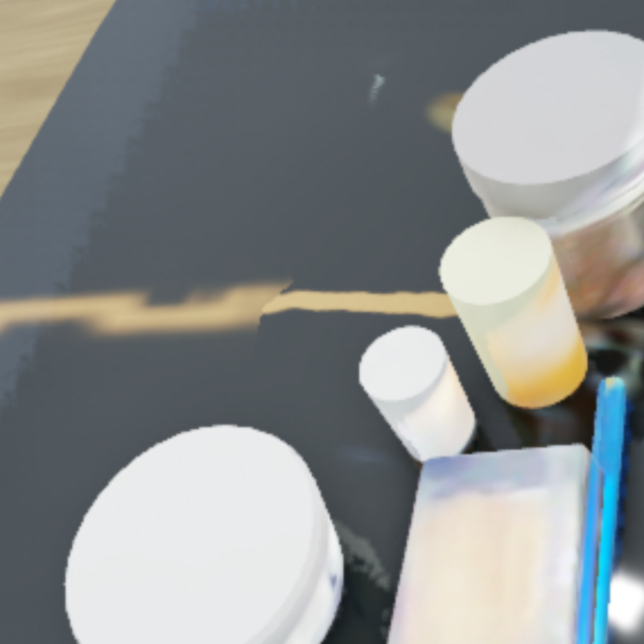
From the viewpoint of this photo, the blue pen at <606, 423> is 17.5 inches away.
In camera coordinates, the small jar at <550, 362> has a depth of 17.9 inches.
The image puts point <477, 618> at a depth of 15.7 inches.
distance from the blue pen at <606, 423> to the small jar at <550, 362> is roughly 1.4 inches
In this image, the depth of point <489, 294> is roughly 16.8 inches.
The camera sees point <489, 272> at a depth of 17.0 inches.
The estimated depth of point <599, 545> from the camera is 16.2 inches.
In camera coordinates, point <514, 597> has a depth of 15.5 inches.
